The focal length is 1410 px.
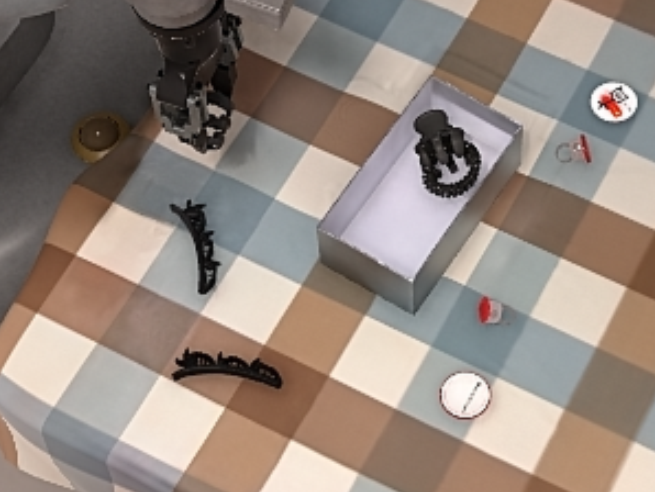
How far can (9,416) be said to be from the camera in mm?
1227

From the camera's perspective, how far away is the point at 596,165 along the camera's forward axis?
1.294 m

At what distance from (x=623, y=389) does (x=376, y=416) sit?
8.35 inches

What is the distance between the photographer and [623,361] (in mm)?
1202

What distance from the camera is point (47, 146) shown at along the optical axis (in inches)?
60.41

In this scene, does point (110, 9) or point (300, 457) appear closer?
point (300, 457)

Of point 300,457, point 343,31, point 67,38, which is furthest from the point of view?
point 67,38

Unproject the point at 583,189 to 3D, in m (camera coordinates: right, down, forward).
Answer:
(0.234, -0.052, 1.283)

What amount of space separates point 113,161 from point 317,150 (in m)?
0.188

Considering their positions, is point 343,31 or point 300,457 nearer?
point 300,457

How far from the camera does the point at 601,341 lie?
1212 mm

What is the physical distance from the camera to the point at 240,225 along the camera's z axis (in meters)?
1.287

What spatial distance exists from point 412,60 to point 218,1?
1.238 ft

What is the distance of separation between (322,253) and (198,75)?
0.740 feet

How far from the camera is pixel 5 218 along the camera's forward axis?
1.500m

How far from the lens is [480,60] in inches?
53.39

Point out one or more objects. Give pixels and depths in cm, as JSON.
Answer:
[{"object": "red rimmed pin badge", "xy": [467, 392], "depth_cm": 119.4}, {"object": "long black hair clip", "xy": [192, 367], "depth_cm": 121.0}]

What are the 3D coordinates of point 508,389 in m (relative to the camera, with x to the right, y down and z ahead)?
(0.155, 0.123, 1.196)
